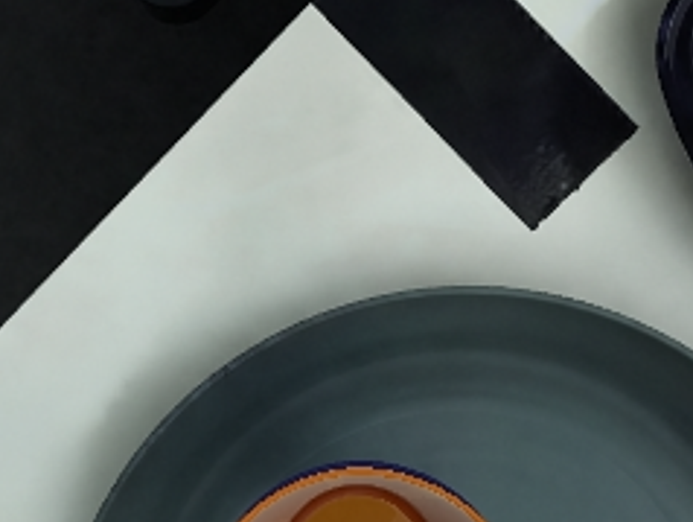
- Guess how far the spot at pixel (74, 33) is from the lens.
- 1.127 meters
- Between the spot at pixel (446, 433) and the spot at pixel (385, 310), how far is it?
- 0.051 meters
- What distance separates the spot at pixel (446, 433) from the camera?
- 0.308 meters
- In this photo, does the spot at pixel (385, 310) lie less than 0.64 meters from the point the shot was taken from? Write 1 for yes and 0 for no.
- 1
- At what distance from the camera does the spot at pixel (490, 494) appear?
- 0.306 meters
